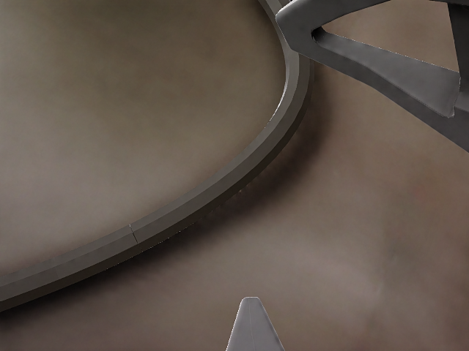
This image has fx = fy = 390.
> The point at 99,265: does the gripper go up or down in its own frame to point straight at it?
Down.
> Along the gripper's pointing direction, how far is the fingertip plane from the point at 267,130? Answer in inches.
4.0 inches.
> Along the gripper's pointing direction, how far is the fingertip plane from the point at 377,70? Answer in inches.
1.5 inches.
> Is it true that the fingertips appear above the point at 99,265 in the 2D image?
No.
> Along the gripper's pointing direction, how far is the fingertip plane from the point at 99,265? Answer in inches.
2.0 inches.
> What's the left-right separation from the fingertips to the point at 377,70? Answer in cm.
Right 3.8 centimeters.
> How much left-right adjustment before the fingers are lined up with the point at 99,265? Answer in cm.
Left 6.4 centimeters.
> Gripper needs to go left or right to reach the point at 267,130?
Right.
